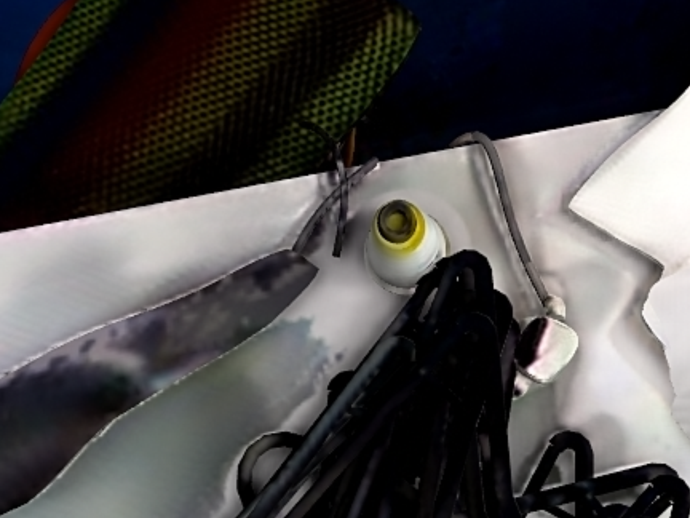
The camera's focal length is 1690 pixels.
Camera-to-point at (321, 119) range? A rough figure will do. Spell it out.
One hundred forty-eight centimetres
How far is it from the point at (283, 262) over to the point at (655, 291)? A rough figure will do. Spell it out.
Twenty-seven centimetres
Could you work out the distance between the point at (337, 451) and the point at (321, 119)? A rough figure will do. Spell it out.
Thirty-nine centimetres
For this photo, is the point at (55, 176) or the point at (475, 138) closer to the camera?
The point at (475, 138)
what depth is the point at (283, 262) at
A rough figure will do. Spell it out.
One hundred twenty-three centimetres
